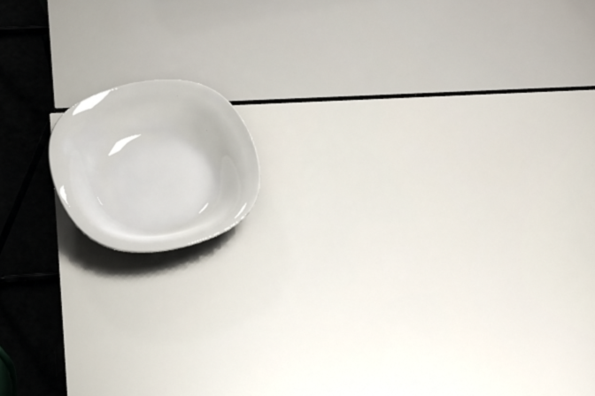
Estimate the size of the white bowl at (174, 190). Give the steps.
True size ≈ 21.2 cm
Edge pixels: (55, 190), (253, 141)
Apparent size = sqrt((253 - 55)^2 + (190 - 141)^2) = 204 px
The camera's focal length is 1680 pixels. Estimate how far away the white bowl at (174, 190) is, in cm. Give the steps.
Distance from the camera = focal length * true size / apparent size = 1680 * 21.2 / 204 = 174.6 cm
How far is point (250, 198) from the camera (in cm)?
170.9
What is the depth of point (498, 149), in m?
1.822
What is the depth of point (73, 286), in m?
1.680
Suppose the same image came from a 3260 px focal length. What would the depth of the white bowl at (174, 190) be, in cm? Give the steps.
Distance from the camera = focal length * true size / apparent size = 3260 * 21.2 / 204 = 338.8 cm
